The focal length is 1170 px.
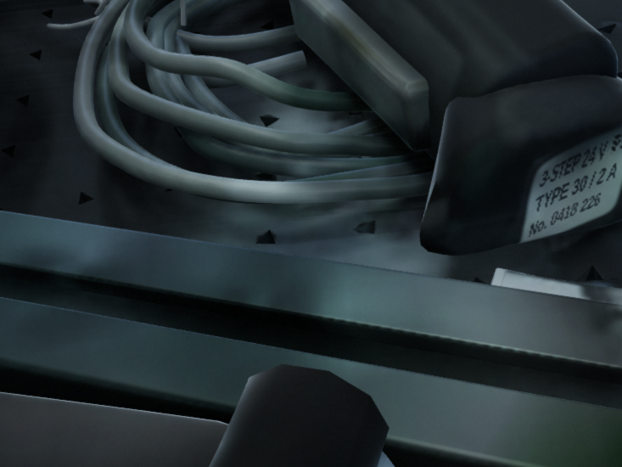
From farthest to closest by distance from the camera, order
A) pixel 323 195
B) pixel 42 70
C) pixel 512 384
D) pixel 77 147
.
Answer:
pixel 42 70, pixel 77 147, pixel 323 195, pixel 512 384

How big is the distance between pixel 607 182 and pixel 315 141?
69 mm

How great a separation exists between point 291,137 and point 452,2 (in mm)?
50

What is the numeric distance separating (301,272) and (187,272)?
22mm

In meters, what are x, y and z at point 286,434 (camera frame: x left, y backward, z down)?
(0.004, -0.168, 0.029)

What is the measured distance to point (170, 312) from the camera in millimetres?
234

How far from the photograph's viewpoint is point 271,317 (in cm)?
21.8

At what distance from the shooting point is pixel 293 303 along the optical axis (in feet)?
0.713

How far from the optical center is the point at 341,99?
11.85 inches

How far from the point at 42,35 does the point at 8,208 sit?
8.8 cm

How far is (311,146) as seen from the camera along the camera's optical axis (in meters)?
0.283

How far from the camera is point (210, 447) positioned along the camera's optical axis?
186 mm

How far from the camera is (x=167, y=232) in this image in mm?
301

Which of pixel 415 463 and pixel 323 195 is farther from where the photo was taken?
pixel 323 195

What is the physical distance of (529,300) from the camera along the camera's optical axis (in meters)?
0.210

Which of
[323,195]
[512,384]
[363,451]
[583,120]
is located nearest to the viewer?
[363,451]

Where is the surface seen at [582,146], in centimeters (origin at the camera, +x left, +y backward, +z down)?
(-5.8, -25.2, -1.9)

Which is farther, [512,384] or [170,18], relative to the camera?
[170,18]

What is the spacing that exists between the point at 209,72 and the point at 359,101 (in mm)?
39

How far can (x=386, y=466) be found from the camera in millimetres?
179

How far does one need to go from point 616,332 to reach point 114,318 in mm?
91

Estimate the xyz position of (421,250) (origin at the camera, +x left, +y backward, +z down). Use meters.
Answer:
(-0.027, -0.283, 0.004)

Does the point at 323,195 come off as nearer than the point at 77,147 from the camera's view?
Yes
